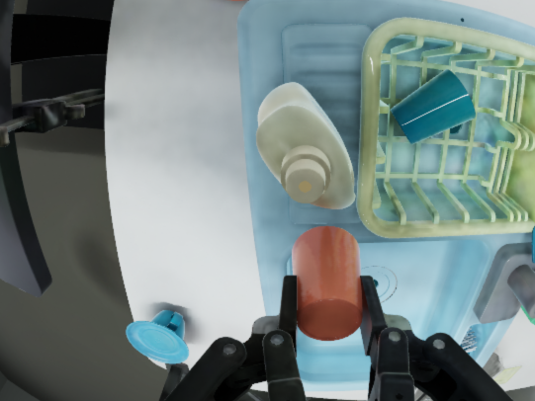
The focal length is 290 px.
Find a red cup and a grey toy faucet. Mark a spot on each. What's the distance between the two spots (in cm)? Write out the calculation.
Red cup: at (324, 258), depth ≈ 14.3 cm
Grey toy faucet: at (506, 288), depth ≈ 21.0 cm
Gap in the image plane ≈ 17.3 cm
Depth gap = 21.0 − 14.3 = 6.7 cm
Total distance = √(gap in the image plane² + depth gap²) = √(17.3² + 6.7²) = 18.6 cm
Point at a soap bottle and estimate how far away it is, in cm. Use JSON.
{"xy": [277, 117], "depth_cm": 9.6}
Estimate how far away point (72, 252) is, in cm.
119.3
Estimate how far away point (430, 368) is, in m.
0.101
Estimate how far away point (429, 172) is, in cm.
23.8
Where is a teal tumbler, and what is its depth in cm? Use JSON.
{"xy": [437, 115], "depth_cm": 17.4}
